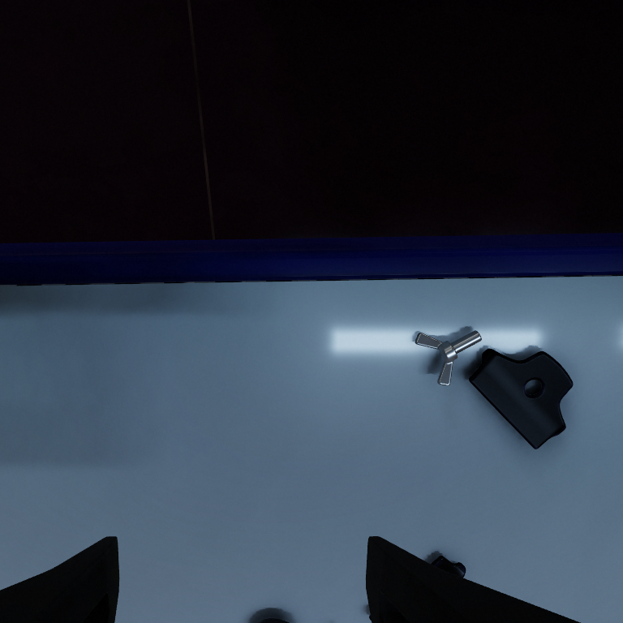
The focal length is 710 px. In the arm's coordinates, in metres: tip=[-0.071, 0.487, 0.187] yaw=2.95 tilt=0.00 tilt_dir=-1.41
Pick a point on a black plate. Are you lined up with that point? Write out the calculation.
Black plate: at (556, 382)
Spot straight below the gripper: (238, 378)
Error right in the image: about 0.130 m
Error up in the image: about 0.000 m
Image right, in the arm's axes = (cos(yaw), sin(yaw)) = (cos(2.95), sin(2.95)) = (-0.982, 0.190)
Image up, in the arm's axes = (-sin(yaw), cos(yaw)) = (-0.190, -0.982)
Move = error right * image right + error up * image up = 0.130 * (-0.982, 0.190) + 0.000 * (-0.190, -0.982) = (-0.128, 0.025) m
Goal = tip + move = (-0.071, 0.487) + (-0.128, 0.025) = (-0.199, 0.512) m
Length of the move = sqrt((-0.128)^2 + 0.025^2) = 0.130 m
Lined up (within 0.02 m)? 0.130 >= 0.02, so no
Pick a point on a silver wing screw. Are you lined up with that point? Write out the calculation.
Silver wing screw: at (445, 379)
Spot straight below the gripper: (238, 378)
Error right in the image: about 0.084 m
Error up in the image: about 0.002 m
Image right, in the arm's axes = (cos(yaw), sin(yaw)) = (cos(2.95), sin(2.95)) = (-0.982, 0.190)
Image up, in the arm's axes = (-sin(yaw), cos(yaw)) = (-0.190, -0.982)
Move = error right * image right + error up * image up = 0.084 * (-0.982, 0.190) + 0.002 * (-0.190, -0.982) = (-0.083, 0.014) m
Goal = tip + move = (-0.071, 0.487) + (-0.083, 0.014) = (-0.154, 0.501) m
Length of the move = sqrt((-0.083)^2 + 0.014^2) = 0.084 m
Lined up (within 0.02 m)? 0.084 >= 0.02, so no
